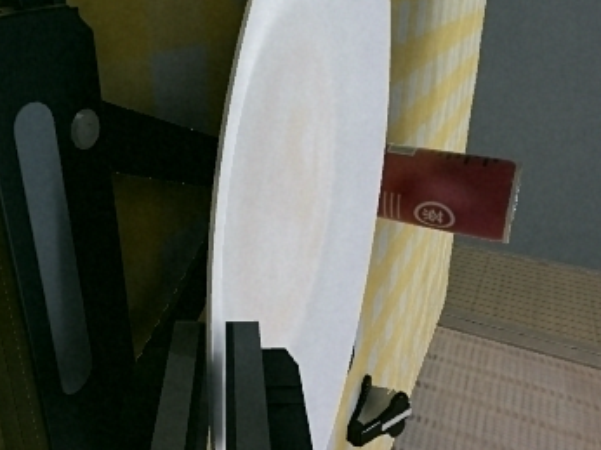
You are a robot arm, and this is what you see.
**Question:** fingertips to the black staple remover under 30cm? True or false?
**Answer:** false

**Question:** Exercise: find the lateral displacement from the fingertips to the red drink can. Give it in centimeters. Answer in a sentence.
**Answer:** The lateral shift required before the jaws line up with the red drink can is 13.9cm right.

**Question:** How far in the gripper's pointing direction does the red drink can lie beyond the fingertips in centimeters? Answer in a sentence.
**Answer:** Measured along the approach axis, the fingertips are short of the red drink can by 22.1cm.

